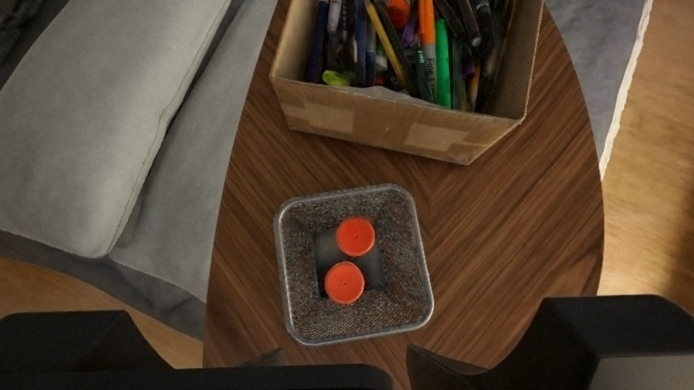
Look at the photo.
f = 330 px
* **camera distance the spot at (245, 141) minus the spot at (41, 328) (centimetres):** 30.9
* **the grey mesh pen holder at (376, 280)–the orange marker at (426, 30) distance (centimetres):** 24.7
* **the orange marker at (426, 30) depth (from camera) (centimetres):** 31.7
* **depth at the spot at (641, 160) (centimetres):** 133.2
